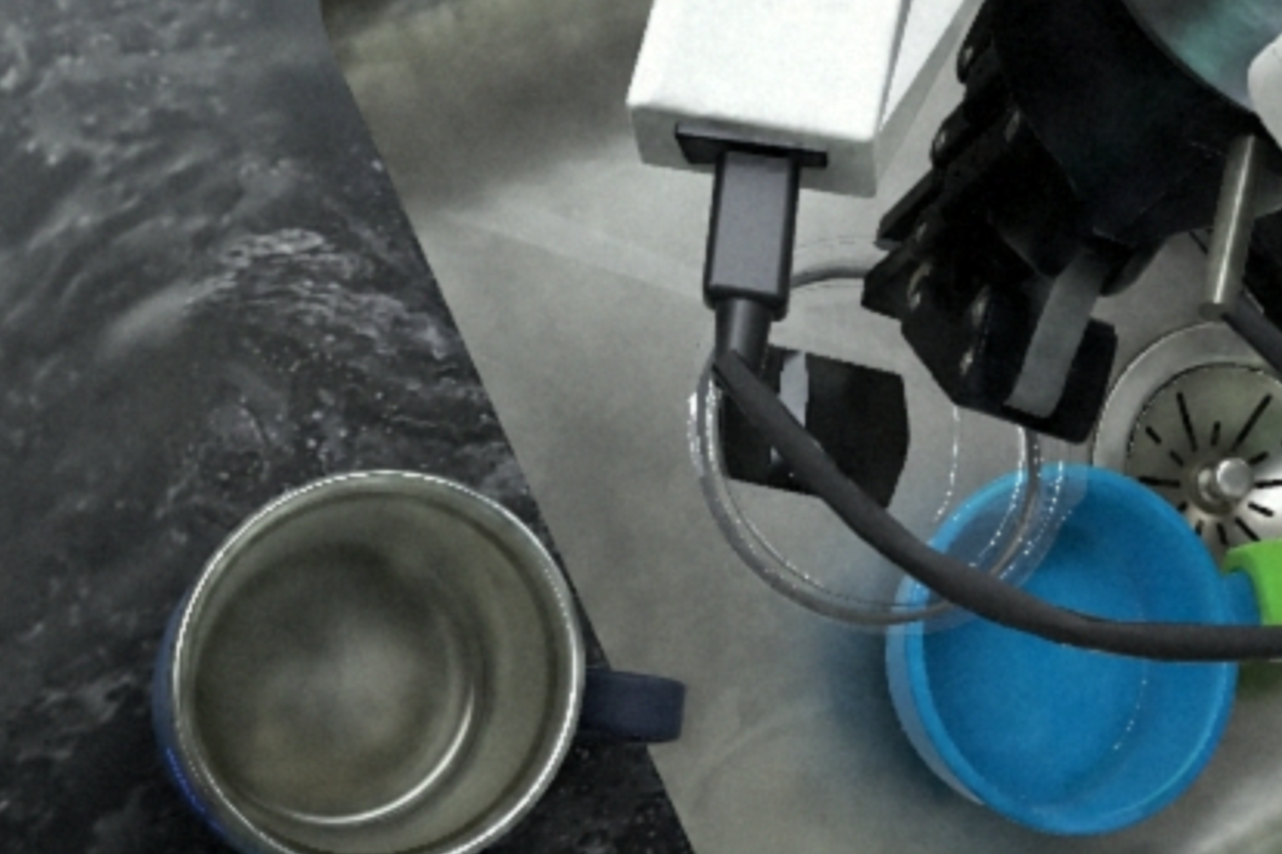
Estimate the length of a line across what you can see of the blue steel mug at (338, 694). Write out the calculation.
Actual size ≈ 10.0 cm
Opposite edges: (173, 787), (559, 572)
Apparent size = √((559 - 173)² + (787 - 572)²) = 442 px
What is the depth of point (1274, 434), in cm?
93.0
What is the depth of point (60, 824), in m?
0.614
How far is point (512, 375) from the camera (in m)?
0.822
